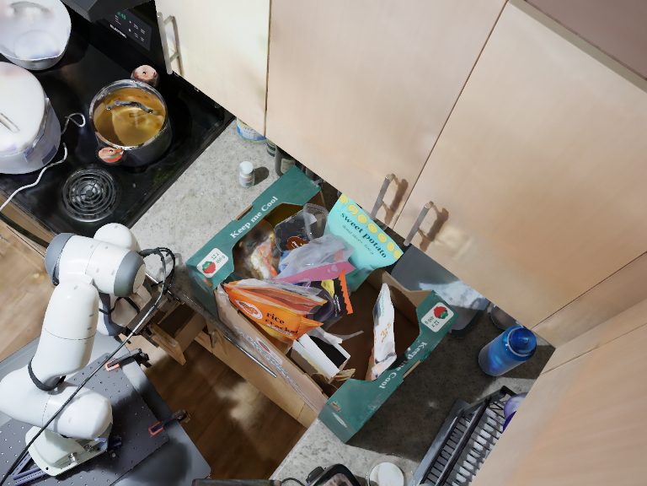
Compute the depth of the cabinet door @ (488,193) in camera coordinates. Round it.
4 feet
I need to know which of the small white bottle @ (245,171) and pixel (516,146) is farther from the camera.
the small white bottle @ (245,171)
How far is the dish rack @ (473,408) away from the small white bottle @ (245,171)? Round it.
3 feet
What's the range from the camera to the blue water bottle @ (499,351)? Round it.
6 feet
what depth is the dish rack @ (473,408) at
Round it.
6 feet
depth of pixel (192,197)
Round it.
7 feet
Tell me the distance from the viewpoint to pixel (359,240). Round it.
6 feet
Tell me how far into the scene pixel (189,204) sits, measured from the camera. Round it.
7 feet
